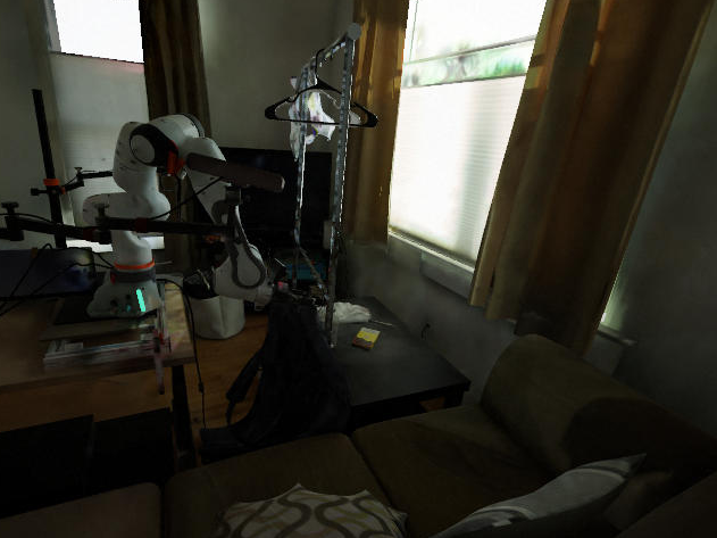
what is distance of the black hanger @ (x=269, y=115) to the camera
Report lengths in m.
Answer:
1.39 metres
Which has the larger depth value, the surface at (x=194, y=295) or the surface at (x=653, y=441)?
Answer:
The surface at (x=194, y=295)
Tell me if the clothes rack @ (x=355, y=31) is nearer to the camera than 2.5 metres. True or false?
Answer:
True
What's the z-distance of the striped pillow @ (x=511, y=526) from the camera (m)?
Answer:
0.71 metres
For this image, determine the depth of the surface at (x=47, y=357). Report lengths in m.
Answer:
0.98 metres
